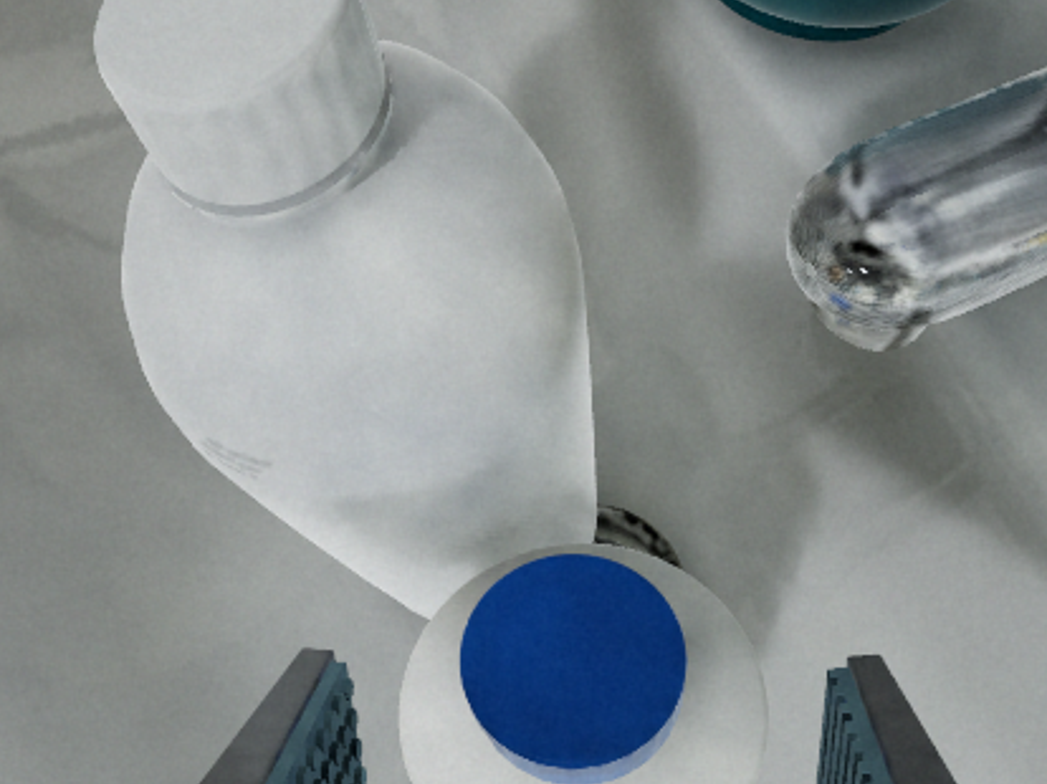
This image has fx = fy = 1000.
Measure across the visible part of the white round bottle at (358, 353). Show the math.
True size ≈ 6.9 cm
Opposite edges: (189, 439), (576, 244)
Apparent size = √((576 - 189)² + (439 - 244)²) = 433 px
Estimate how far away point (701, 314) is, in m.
0.311
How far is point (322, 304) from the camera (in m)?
0.126
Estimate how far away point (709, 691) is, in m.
0.164
